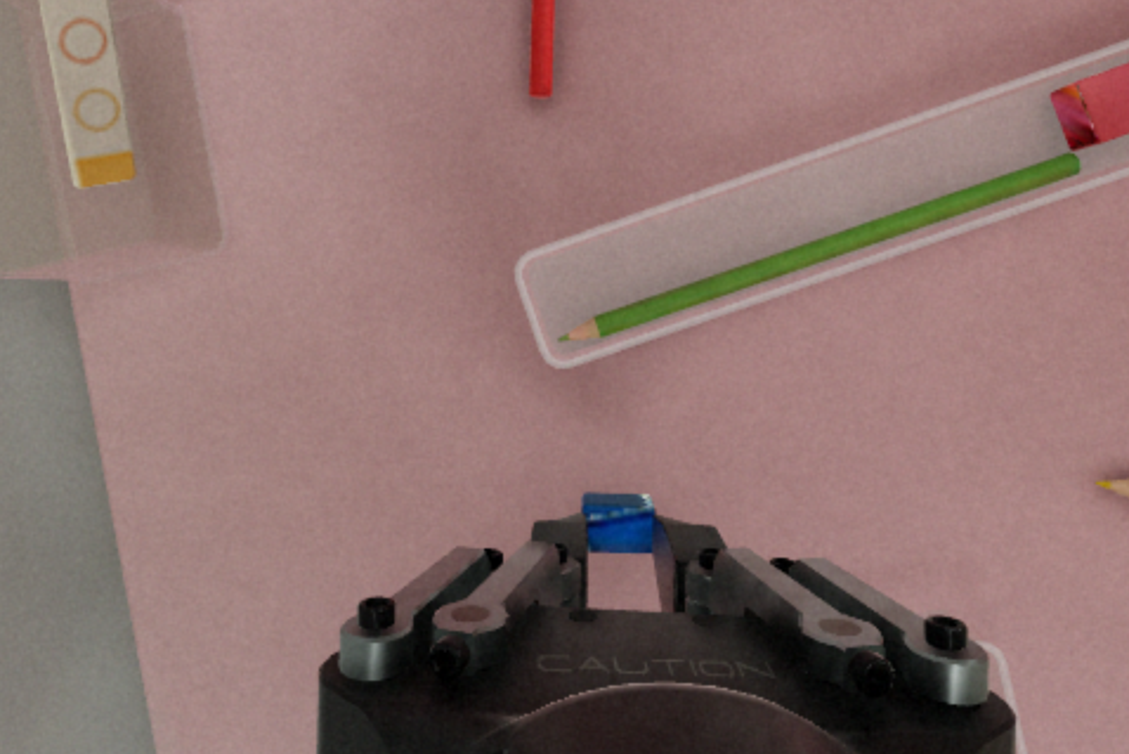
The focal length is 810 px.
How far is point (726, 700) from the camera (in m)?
0.08
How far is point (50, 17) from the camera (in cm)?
23.3
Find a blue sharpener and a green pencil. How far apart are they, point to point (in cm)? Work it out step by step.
Blue sharpener: at (627, 533), depth ~ 21.6 cm
Green pencil: at (936, 213), depth ~ 25.2 cm
Gap across the image ~ 13.4 cm
Depth gap = 25.2 - 21.6 = 3.6 cm
Distance = sqrt(gap across the image**2 + depth gap**2) = sqrt(13.4**2 + 3.6**2) = 13.9 cm
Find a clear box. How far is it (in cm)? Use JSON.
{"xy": [81, 124], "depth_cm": 23.2}
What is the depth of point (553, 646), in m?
0.12
